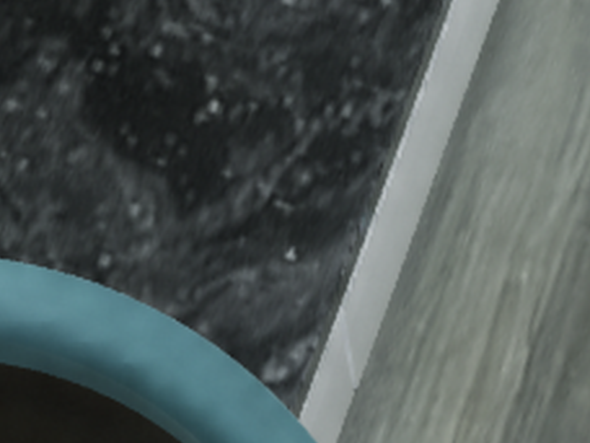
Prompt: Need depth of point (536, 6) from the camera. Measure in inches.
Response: 45.4 in.

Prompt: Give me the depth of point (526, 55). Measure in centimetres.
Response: 114.6 cm.

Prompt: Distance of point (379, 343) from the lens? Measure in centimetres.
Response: 111.0 cm.

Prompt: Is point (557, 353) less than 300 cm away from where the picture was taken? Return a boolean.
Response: True

